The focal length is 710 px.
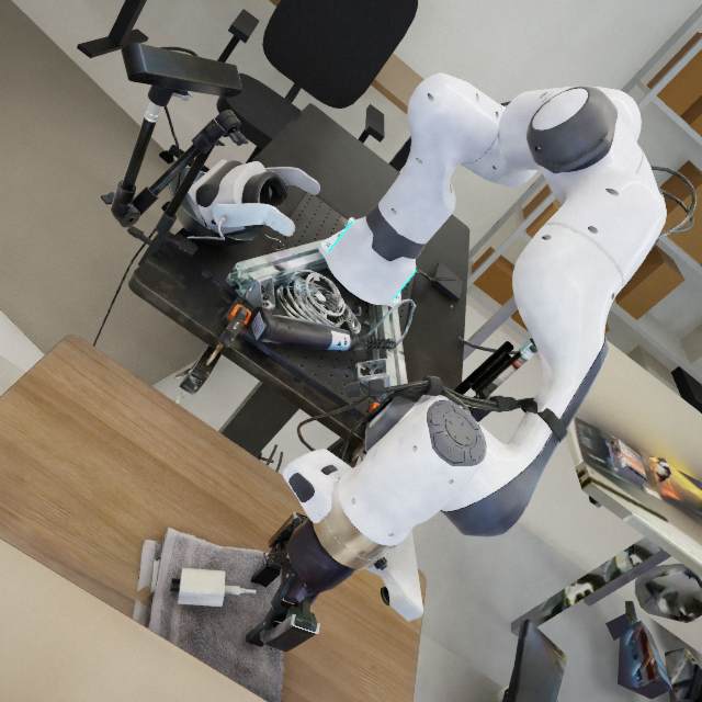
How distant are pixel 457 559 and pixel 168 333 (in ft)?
3.91

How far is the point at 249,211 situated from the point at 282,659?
2.077 ft

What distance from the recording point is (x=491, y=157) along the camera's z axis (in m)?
1.11

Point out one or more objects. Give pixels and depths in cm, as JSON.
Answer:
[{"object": "headset", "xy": [242, 188], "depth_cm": 112.2}, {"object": "black cylinder", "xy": [281, 335], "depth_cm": 105.2}, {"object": "white charger", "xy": [204, 585], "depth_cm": 77.0}]

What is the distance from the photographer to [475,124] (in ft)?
3.53

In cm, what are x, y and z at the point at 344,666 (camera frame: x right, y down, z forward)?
(-0.7, 38.8, 86.9)

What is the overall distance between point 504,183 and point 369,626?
0.73 m

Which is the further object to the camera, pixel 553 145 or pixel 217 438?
pixel 217 438

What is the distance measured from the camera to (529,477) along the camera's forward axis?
724 mm

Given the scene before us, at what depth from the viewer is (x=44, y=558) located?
2.391 feet

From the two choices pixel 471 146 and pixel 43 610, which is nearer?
pixel 43 610

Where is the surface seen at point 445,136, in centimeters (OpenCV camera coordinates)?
(14.5, -32.8, 107.9)

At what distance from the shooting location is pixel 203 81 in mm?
831

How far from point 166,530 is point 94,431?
15.3 centimetres

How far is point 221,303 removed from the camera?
3.578 ft

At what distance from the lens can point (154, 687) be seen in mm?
577

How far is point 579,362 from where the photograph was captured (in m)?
0.74

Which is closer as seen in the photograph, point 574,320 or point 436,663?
point 574,320
